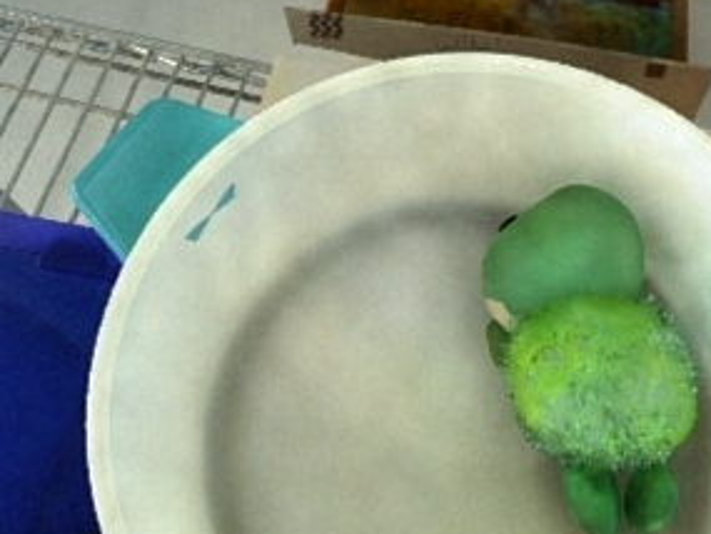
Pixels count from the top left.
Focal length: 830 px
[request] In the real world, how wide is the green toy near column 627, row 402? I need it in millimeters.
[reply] 40mm.
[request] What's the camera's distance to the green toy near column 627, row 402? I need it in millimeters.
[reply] 168mm.
